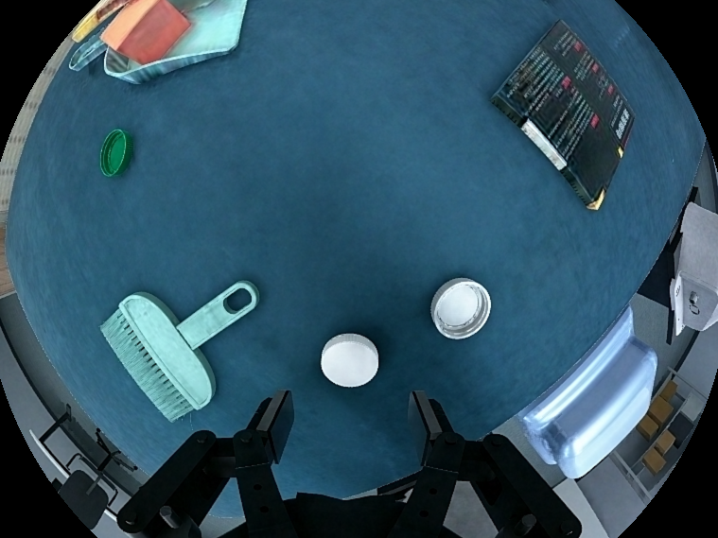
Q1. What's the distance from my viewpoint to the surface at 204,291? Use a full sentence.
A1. Measured from the camera, the surface at 204,291 is 15.9 cm away.

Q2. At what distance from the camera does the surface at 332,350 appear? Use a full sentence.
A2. From the look of it, the surface at 332,350 is 15.8 cm from the camera.

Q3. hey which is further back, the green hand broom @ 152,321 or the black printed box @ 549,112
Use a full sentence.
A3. Between the green hand broom @ 152,321 and the black printed box @ 549,112, the greater distance from the camera belongs to the green hand broom.

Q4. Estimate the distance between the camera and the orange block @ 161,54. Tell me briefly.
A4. The orange block @ 161,54 is at a depth of 10.6 cm.

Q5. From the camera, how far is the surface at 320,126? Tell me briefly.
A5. The surface at 320,126 is at a depth of 13.5 cm.

